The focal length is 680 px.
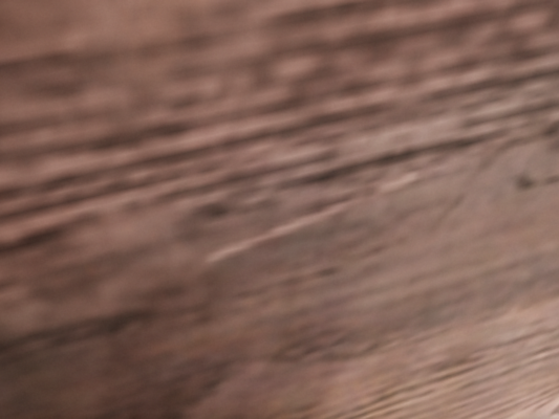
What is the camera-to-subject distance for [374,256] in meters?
0.099

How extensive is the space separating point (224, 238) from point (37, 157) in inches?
1.04

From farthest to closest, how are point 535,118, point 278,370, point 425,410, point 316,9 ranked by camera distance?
point 425,410
point 278,370
point 535,118
point 316,9

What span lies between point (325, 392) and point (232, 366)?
2.4cm

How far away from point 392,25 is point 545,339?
0.092 metres

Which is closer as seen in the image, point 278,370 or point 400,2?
point 400,2

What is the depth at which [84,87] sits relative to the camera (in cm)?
6.4

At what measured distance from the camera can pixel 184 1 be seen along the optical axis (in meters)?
0.062

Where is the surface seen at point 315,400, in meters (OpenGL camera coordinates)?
(0.006, -0.035, -0.123)

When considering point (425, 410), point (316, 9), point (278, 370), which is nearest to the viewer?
point (316, 9)

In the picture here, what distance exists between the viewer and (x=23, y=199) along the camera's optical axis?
70mm

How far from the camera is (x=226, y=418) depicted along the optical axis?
11.6cm

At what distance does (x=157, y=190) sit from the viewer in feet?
0.249

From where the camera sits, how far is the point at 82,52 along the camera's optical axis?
0.202ft

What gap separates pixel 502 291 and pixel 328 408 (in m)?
0.038

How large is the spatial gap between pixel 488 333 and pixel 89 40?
0.096m

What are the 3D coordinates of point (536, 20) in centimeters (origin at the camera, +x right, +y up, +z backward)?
(3.0, 2.2, -7.9)

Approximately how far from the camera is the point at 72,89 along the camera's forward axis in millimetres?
64

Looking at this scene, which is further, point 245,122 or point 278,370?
point 278,370

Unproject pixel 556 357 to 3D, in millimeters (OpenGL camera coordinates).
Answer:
(60, -32, -148)

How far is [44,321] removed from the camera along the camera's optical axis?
0.084 m

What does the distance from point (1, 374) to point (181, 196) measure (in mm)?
35

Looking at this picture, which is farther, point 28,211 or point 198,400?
point 198,400
